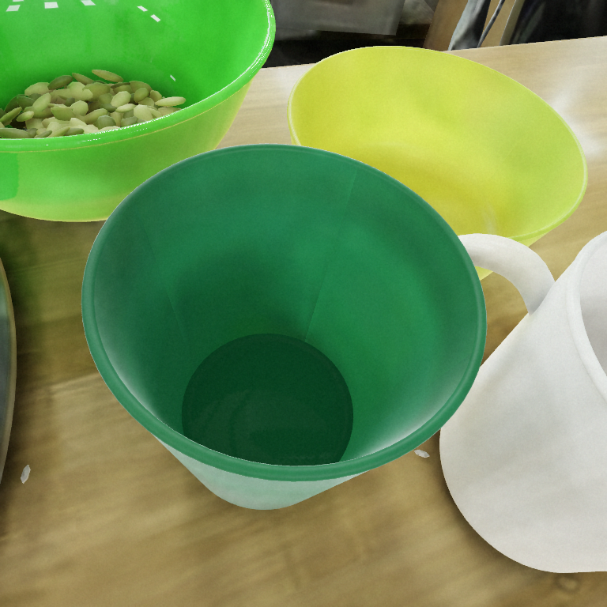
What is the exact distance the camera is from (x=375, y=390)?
0.435 ft

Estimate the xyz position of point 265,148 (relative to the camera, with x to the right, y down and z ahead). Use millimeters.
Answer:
(-9, -36, 108)

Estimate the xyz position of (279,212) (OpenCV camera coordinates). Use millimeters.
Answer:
(-6, -24, 123)

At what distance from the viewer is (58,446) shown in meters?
0.145

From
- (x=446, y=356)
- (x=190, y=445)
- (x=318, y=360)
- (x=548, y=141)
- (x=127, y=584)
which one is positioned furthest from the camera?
(x=548, y=141)

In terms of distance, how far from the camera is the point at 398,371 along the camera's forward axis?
12.0 centimetres

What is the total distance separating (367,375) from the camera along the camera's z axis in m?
0.139

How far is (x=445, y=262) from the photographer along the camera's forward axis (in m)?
0.102

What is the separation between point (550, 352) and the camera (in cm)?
9.7

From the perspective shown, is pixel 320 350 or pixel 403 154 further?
pixel 403 154

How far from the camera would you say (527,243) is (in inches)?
6.25

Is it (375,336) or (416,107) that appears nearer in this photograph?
(375,336)

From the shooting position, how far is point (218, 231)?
12.1 centimetres

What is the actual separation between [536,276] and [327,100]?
0.140 metres

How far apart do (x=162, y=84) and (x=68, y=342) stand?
14.2cm

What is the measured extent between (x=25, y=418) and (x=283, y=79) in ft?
0.747

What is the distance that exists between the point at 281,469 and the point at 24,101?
0.222 metres

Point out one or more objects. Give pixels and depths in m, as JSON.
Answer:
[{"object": "dark green cup", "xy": [269, 272], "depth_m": 0.139}]
